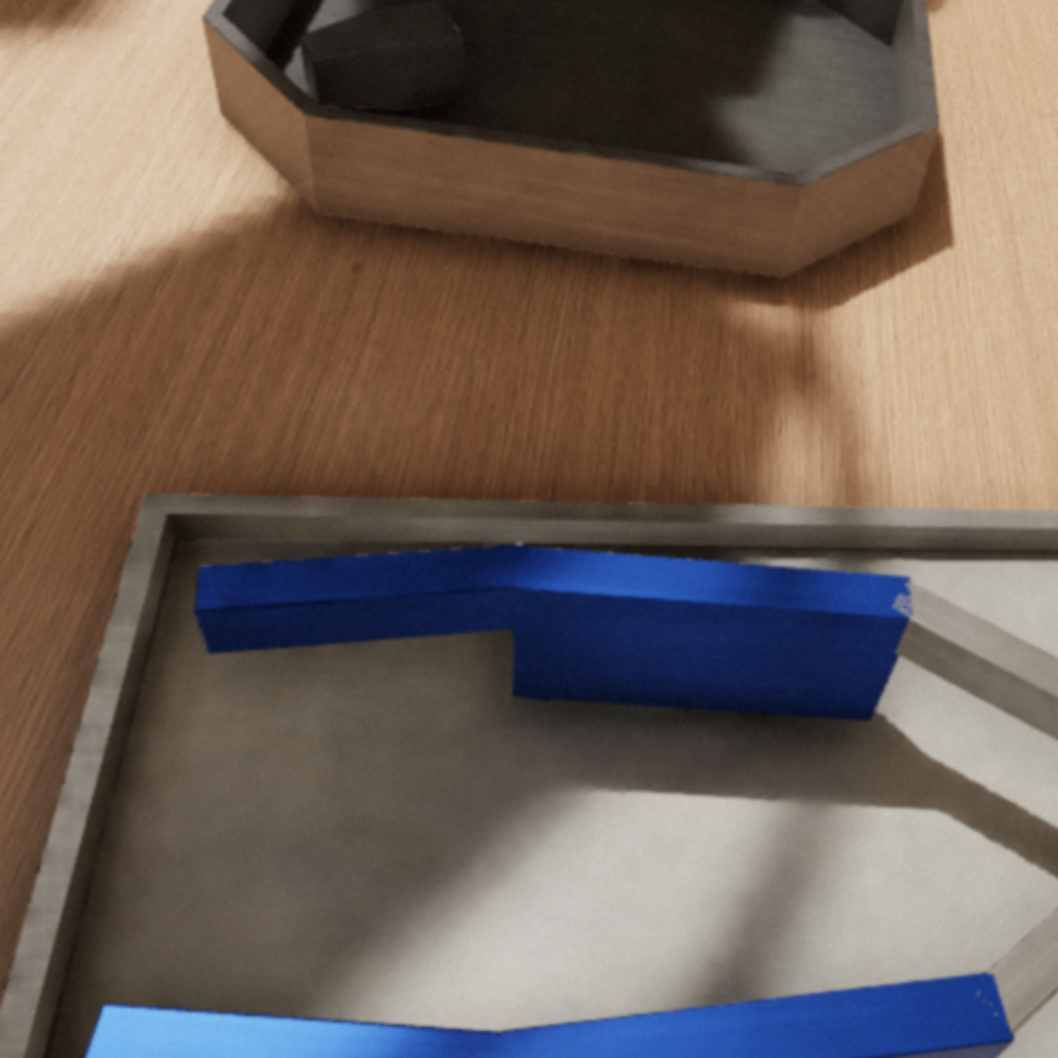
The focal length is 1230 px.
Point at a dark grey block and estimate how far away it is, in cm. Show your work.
Location: (377, 40)
Endpoints: (305, 71), (461, 48)
Size in the image = √((461 − 305)² + (71 − 48)²) = 158 px
Actual size ≈ 2.8 cm
Distance from the camera = focal length × actual size ÷ size in the image = 1230 × 2.8 ÷ 158 = 21.8 cm
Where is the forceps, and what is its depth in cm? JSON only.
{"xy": [653, 638], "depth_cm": 13.6}
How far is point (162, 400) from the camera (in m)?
0.179
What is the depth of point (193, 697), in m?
0.144
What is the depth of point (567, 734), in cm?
14.7
